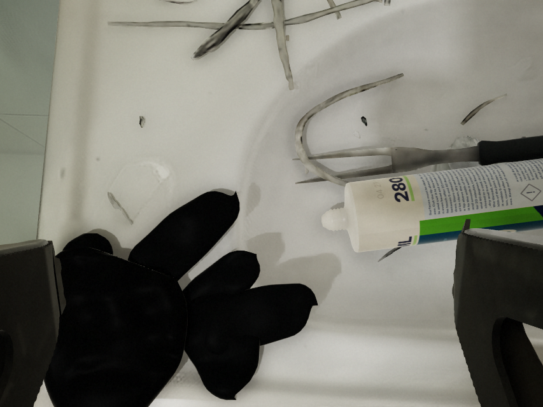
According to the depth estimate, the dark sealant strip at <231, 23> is 35.9 cm from the camera.
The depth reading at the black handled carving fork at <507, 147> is 40.3 cm.
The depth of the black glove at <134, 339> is 32.0 cm.
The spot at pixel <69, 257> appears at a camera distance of 32.7 cm.
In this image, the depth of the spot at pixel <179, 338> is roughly 32.1 cm.
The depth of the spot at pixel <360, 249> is 39.0 cm.
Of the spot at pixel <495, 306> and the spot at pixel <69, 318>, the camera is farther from the spot at pixel <69, 318>.
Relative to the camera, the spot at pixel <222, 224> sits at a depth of 33.9 cm.
